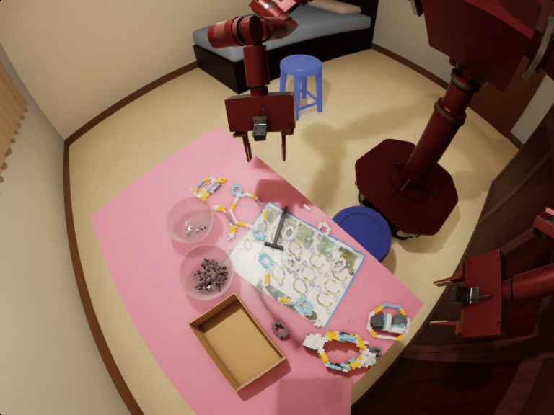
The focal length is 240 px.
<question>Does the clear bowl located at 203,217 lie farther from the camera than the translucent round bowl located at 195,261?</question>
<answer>Yes.</answer>
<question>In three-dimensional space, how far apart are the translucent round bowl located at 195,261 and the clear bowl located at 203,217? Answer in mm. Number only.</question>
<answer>141</answer>
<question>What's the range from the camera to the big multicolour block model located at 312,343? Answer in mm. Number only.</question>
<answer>442</answer>
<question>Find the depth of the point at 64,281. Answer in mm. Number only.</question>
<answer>921</answer>
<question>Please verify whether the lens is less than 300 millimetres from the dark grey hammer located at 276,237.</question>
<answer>No.</answer>
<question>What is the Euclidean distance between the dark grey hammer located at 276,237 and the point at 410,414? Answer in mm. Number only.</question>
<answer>708</answer>
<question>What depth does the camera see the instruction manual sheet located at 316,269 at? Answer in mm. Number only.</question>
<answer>566</answer>
